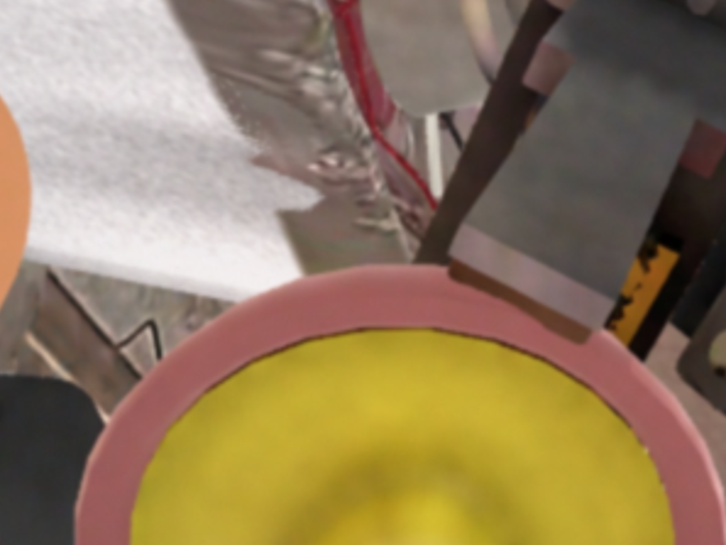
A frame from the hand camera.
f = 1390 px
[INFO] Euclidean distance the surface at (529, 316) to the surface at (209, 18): 19.2 in
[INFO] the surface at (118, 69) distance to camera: 26.6 in
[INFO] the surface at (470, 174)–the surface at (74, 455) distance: 24.2 in
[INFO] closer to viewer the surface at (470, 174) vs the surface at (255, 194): the surface at (470, 174)
